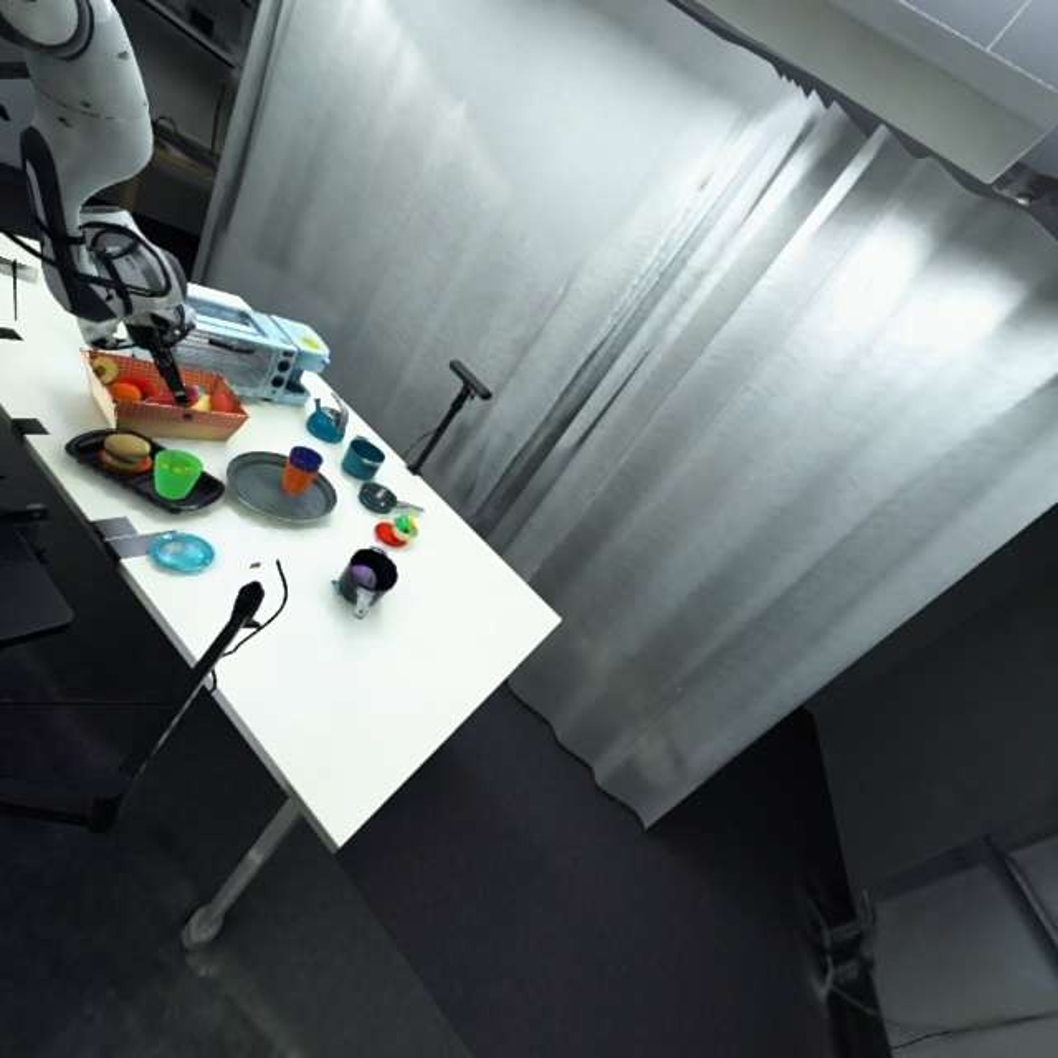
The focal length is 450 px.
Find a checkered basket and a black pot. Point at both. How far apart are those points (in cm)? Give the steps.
Checkered basket: at (205, 428), depth: about 107.7 cm
Black pot: at (354, 594), depth: about 97.0 cm
Offset in the image plane: about 55.4 cm
Depth offset = 107.7 - 97.0 = 10.7 cm
Straight-line distance = sqrt(offset in the image plane^2 + depth offset^2) = sqrt(55.4^2 + 10.7^2) = 56.4 cm
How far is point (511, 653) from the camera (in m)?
1.196
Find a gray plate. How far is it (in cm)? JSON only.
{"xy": [257, 490], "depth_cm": 108.1}
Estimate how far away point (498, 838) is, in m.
1.626
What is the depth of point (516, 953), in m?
1.394
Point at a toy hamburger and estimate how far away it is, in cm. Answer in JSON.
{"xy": [123, 462], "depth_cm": 88.2}
